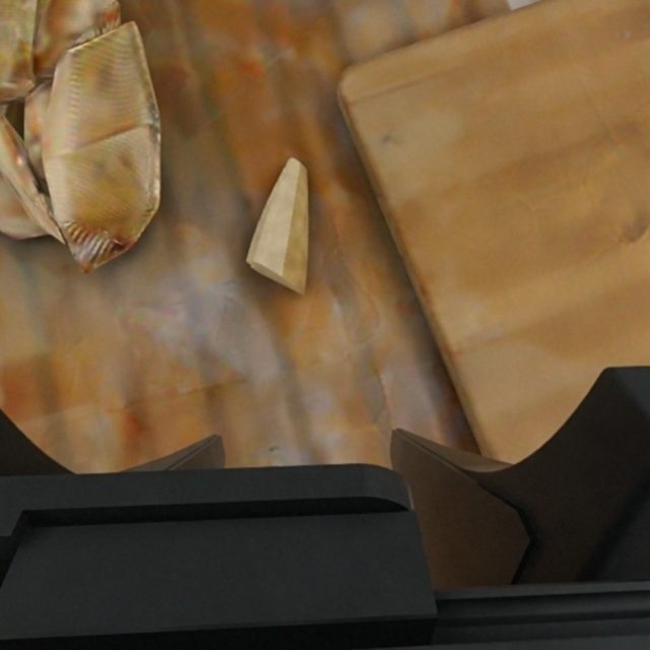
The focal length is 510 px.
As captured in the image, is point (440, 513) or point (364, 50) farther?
point (364, 50)

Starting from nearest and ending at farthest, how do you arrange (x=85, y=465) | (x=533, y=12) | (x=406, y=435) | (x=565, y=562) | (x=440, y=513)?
(x=565, y=562)
(x=440, y=513)
(x=406, y=435)
(x=85, y=465)
(x=533, y=12)

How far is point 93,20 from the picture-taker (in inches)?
10.20

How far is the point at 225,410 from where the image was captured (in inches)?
10.39

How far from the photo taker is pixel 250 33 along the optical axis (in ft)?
0.970

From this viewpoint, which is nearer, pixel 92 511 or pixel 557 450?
pixel 92 511

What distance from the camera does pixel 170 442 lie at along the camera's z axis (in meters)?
0.261

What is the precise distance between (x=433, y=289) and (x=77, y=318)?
0.607 feet

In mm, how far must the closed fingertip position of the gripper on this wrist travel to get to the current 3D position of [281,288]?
127

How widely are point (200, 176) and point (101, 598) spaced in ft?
0.896

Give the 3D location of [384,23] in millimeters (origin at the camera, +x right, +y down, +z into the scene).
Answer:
(34, -175, 298)

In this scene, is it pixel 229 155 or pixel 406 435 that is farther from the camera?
pixel 229 155

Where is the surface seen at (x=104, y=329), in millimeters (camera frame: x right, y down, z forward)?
(-116, 2, 269)

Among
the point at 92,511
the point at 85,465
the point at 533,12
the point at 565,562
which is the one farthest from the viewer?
the point at 533,12

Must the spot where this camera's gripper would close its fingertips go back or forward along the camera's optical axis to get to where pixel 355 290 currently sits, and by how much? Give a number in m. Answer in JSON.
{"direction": "forward", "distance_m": 0.113}

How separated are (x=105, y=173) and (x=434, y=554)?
0.219 metres

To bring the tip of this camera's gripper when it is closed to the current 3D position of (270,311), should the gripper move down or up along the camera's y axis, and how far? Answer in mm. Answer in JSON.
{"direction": "up", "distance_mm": 44}

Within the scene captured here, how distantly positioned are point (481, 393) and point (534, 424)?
2.9 cm

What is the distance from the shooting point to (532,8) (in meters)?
0.283

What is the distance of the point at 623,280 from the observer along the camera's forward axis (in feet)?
0.857

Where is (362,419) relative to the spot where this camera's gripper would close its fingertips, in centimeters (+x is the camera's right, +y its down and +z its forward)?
(2.5, 1.2, 10.3)

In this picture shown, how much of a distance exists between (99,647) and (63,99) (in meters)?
0.262

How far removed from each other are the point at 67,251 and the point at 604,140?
0.957ft

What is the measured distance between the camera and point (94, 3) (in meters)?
0.261

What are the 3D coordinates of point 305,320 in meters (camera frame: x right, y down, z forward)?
(-0.010, -0.002, 0.272)

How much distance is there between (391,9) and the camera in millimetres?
299

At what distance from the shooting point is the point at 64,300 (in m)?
0.271
